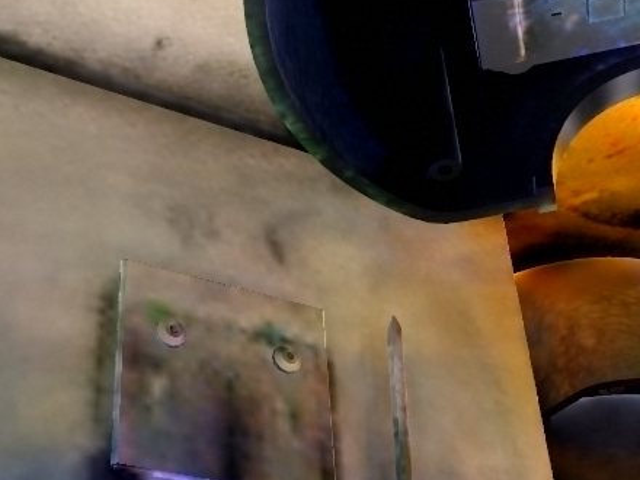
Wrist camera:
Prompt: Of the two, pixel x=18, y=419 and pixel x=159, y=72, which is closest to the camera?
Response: Pixel x=18, y=419

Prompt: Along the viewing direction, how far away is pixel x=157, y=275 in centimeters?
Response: 18.3 cm

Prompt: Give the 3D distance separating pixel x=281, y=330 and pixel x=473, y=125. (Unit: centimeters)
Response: 4.4 cm

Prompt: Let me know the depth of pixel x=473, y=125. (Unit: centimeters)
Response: 18.1 cm

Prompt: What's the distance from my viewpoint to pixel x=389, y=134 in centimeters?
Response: 17.4 cm

